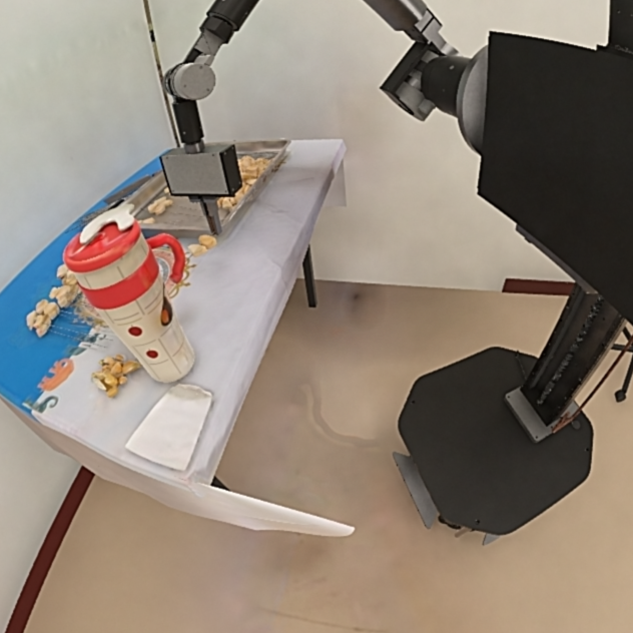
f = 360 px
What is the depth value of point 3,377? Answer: Approx. 52 centimetres.
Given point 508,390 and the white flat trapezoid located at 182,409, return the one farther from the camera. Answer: Point 508,390.
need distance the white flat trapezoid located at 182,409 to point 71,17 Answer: Approx. 127 centimetres.
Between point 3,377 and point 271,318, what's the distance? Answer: Approx. 58 centimetres.
